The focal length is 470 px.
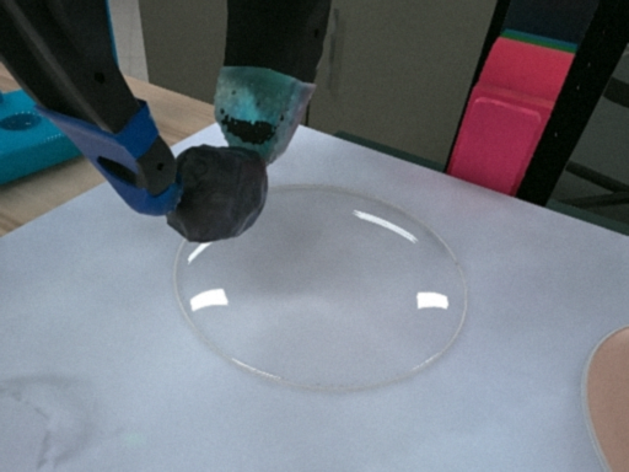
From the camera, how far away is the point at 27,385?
113mm

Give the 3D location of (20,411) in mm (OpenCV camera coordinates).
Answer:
(-68, 40, 108)

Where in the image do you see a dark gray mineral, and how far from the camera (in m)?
(229,176), 0.114 m

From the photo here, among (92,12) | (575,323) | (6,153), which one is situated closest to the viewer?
(92,12)

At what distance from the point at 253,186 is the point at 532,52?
5.65 inches

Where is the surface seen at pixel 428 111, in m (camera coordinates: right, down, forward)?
(0.201, -0.220, 0.826)

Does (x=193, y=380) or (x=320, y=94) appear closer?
(x=193, y=380)

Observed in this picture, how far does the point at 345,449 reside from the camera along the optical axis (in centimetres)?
10.8

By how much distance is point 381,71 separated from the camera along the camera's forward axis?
83.2 cm

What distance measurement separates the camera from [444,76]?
781mm

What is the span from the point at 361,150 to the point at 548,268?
97 millimetres

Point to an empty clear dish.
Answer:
[365,312]

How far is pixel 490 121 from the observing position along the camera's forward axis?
19.0 cm

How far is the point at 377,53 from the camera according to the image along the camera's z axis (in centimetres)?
81.8

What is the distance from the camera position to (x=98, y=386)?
11.5 cm

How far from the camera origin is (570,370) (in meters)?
0.13

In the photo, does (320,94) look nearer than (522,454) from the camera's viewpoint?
No

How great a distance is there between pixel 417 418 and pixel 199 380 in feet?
0.18

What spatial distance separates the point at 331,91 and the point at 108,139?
85.9 centimetres
